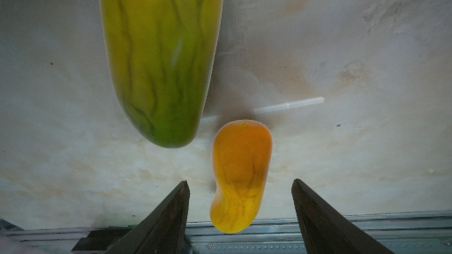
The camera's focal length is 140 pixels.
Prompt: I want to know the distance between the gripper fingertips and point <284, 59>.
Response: Approx. 9.1 cm.

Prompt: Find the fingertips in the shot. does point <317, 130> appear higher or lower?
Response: Higher.

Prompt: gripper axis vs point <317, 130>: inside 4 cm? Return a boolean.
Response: False

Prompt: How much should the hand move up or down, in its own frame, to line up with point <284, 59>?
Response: Up: 7.9 cm.

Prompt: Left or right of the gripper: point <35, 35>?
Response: Left.

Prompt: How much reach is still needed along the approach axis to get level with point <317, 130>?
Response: Approx. 3.8 cm.

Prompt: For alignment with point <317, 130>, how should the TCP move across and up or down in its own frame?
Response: Right: 6.6 cm; up: 2.5 cm.

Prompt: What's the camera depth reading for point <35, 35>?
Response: Approx. 9.0 cm.

